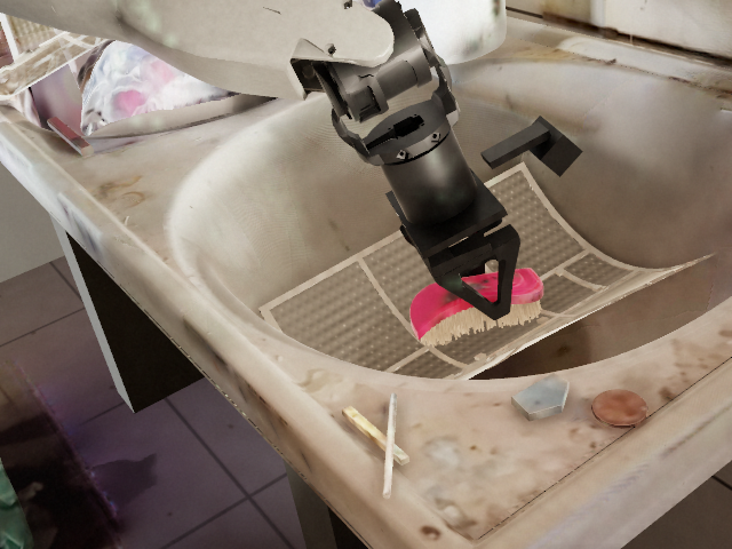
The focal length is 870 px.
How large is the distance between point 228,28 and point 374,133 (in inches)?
5.25

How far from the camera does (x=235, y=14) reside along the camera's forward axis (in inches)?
21.17

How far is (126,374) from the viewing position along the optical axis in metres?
1.876

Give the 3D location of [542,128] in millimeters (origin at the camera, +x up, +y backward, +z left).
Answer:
(105, -627, -127)

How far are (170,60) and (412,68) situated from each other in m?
0.164

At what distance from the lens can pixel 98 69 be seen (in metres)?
0.814

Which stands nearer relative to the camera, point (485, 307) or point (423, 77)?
point (423, 77)

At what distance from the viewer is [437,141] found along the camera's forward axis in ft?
1.928

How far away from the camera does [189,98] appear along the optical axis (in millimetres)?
787

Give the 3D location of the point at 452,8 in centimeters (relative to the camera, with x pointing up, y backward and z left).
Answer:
(24.2, -79.3, -7.9)

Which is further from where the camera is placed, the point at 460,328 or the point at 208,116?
the point at 208,116

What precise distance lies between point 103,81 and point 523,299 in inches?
16.96

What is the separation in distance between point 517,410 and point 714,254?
32.0 cm

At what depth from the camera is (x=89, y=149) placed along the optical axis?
778 mm

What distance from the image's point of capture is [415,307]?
68.3cm

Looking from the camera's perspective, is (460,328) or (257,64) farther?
(460,328)

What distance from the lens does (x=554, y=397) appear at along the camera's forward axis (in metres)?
0.429

